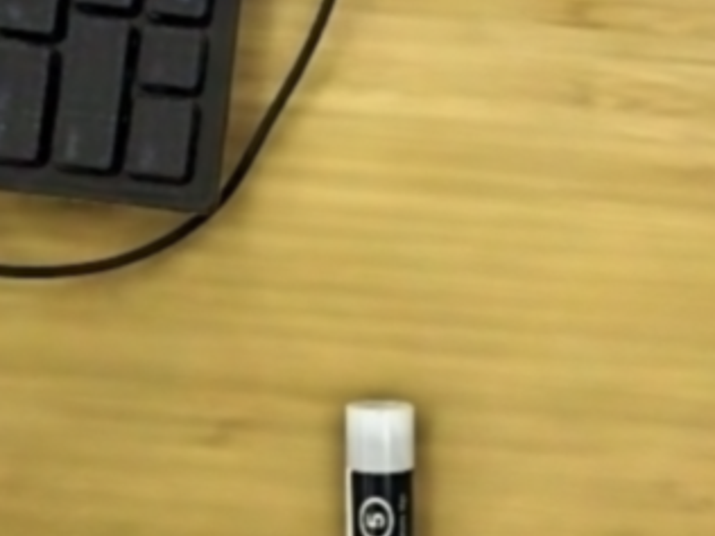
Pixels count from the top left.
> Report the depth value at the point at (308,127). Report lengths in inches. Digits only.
7.7
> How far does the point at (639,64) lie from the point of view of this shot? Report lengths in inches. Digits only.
7.8
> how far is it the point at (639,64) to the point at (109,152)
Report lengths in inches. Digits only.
6.0
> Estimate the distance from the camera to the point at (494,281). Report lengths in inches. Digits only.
7.6
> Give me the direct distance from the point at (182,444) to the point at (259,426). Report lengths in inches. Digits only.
0.9
